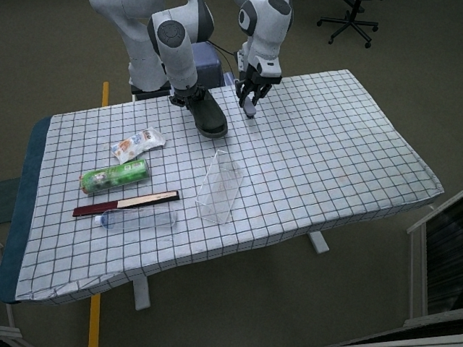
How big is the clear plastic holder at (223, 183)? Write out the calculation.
Actual size: about 21.2 cm
Edge pixels: (206, 219), (231, 156)
Size in the image = sqrt((231 - 206)^2 + (219 - 156)^2) = 68 px
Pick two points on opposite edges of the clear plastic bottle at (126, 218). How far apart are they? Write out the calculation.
Actual size: about 21.5 cm
Edge pixels: (99, 220), (175, 216)
Size in the image = sqrt((175 - 99)^2 + (220 - 216)^2) = 76 px
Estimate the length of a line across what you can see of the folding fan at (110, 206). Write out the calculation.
Actual size: about 33.1 cm
Edge pixels: (73, 213), (179, 194)
Size in the image = sqrt((179 - 73)^2 + (213 - 194)^2) = 108 px
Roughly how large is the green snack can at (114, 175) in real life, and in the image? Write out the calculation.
Actual size: about 19.9 cm
Edge pixels: (80, 185), (144, 168)
Size in the image = sqrt((144 - 80)^2 + (185 - 168)^2) = 66 px
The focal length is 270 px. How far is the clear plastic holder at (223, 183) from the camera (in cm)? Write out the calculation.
Depth = focal length * actual size / size in the image = 270 * 21.2 / 68 = 84.2 cm
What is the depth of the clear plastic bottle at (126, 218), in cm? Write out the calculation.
Depth = focal length * actual size / size in the image = 270 * 21.5 / 76 = 76.4 cm
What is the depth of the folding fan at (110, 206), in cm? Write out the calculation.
Depth = focal length * actual size / size in the image = 270 * 33.1 / 108 = 82.8 cm
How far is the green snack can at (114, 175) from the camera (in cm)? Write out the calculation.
Depth = focal length * actual size / size in the image = 270 * 19.9 / 66 = 81.4 cm
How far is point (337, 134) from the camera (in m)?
1.044
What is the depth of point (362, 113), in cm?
111.2
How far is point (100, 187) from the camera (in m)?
0.852
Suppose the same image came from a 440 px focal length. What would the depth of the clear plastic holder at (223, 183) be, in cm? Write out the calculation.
Depth = focal length * actual size / size in the image = 440 * 21.2 / 68 = 137.2 cm
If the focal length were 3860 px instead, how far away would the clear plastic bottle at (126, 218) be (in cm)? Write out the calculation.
Depth = focal length * actual size / size in the image = 3860 * 21.5 / 76 = 1092.0 cm
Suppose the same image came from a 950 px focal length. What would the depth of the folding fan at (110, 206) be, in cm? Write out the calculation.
Depth = focal length * actual size / size in the image = 950 * 33.1 / 108 = 291.2 cm
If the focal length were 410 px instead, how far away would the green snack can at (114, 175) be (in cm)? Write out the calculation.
Depth = focal length * actual size / size in the image = 410 * 19.9 / 66 = 123.6 cm
